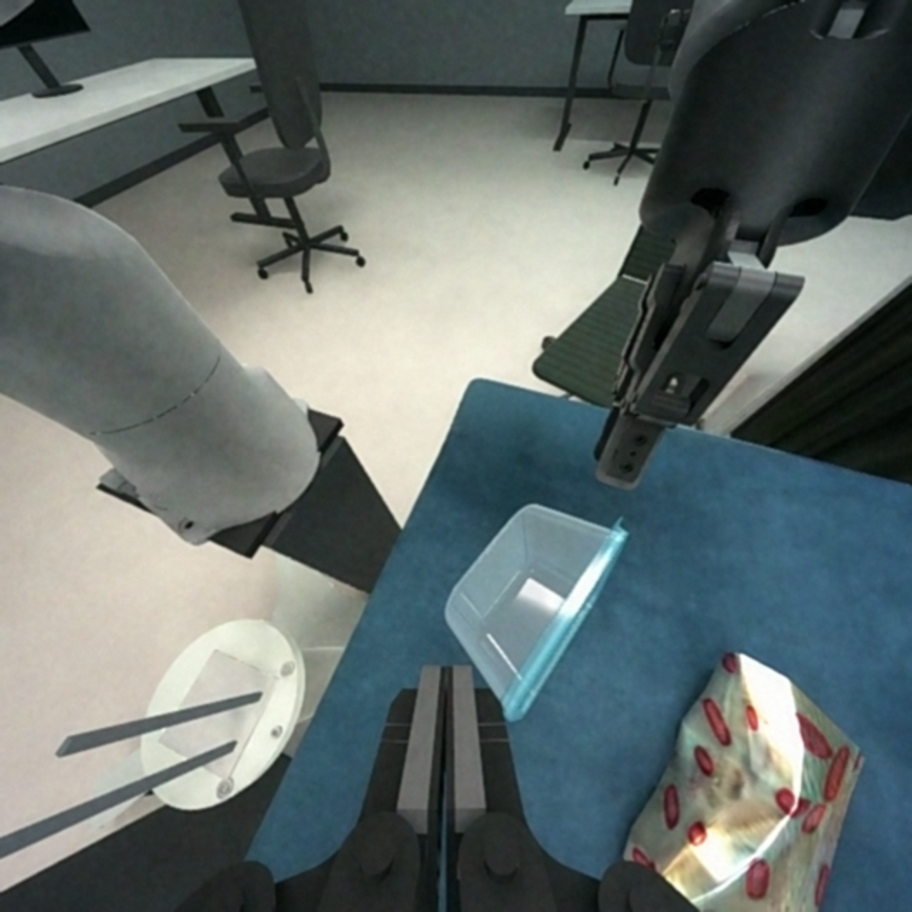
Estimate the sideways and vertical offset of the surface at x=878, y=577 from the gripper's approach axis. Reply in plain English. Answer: To center the surface at x=878, y=577 on the tool axis, the gripper moves 14.4in right and 1.6in down.
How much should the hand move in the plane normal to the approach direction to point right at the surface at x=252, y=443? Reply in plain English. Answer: Aligning the claw with the surface at x=252, y=443 in the gripper's frame takes 6.7in left and 3.0in up.
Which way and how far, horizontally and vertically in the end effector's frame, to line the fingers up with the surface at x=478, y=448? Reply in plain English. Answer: It's 1.1in right and 2.8in up in the gripper's frame.
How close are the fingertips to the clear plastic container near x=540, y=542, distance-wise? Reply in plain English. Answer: Close to 4.2in.
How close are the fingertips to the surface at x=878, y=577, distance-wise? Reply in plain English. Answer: Close to 16.2in.
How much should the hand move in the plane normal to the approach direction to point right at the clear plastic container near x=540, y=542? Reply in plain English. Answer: The gripper should go 2.0in right and 0.7in up.
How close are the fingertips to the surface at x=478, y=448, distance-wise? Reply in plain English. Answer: Close to 11.1in.
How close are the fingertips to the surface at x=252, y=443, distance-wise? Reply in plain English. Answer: Close to 10.4in.
